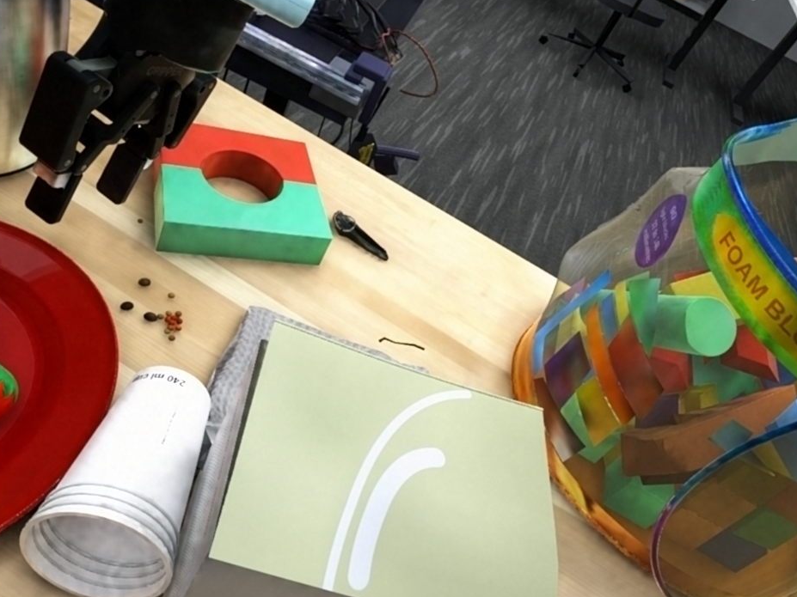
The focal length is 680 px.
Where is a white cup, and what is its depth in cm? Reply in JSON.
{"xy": [130, 551], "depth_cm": 39.1}
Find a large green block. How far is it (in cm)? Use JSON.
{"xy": [301, 227], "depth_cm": 61.3}
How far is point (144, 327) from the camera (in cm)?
51.6
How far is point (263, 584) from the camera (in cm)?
28.3
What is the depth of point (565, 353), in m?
0.55
